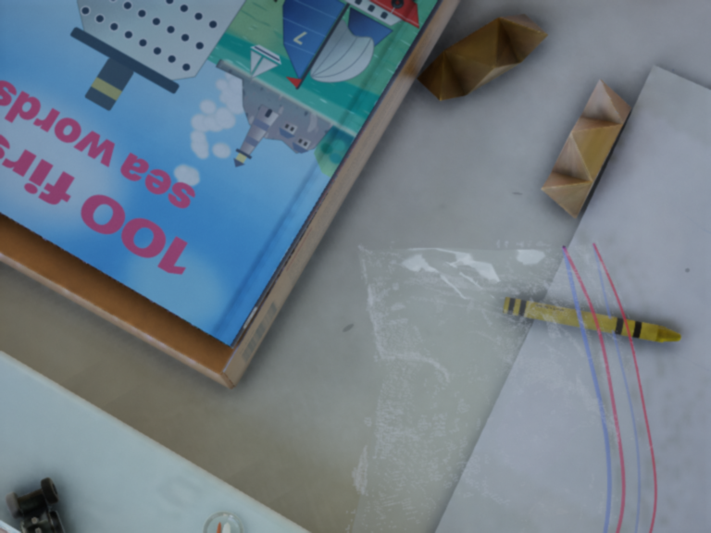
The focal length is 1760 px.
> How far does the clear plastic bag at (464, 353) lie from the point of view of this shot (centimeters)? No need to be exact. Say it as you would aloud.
Seventy-nine centimetres
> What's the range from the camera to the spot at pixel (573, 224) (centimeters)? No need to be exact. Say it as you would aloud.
Eighty-seven centimetres
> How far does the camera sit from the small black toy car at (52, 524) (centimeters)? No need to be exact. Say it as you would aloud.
Seventy-five centimetres
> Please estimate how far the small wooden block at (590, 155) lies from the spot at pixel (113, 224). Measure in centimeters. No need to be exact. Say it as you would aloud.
Twenty-three centimetres
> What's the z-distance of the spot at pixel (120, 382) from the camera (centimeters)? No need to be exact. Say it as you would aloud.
Eighty-six centimetres
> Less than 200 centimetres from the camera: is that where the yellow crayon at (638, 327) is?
Yes
